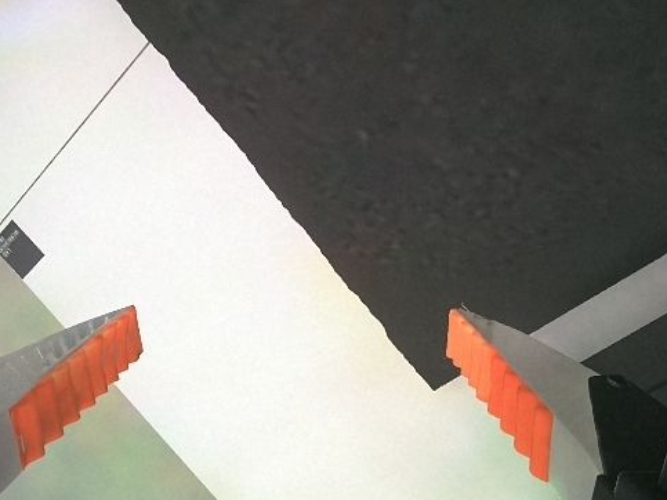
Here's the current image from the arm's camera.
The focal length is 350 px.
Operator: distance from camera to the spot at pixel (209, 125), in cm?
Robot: 27.5
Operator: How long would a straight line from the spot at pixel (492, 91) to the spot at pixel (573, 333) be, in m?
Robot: 0.189
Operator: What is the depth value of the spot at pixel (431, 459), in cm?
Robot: 30.8
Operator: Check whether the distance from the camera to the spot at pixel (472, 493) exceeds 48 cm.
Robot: No
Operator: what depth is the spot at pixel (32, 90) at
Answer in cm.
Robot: 29.1
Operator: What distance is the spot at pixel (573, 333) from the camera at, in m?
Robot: 0.267
